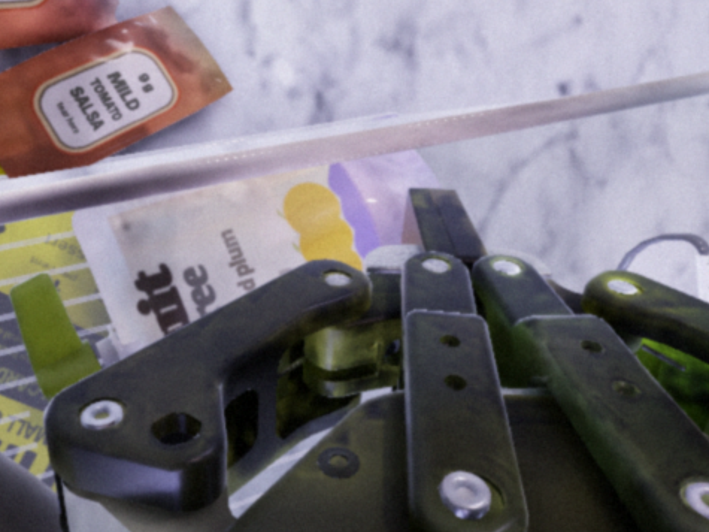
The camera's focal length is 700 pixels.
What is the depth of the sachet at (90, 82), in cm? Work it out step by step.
Actual size ≈ 3.2 cm
Endpoints: (70, 41), (123, 148)
Apparent size = √((123 − 70)² + (148 − 41)²) = 119 px
Distance = focal length × actual size ÷ apparent size = 700 × 3.2 ÷ 119 = 18.8 cm
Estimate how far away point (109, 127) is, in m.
0.194
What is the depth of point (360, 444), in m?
0.087
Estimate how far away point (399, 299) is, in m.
0.125
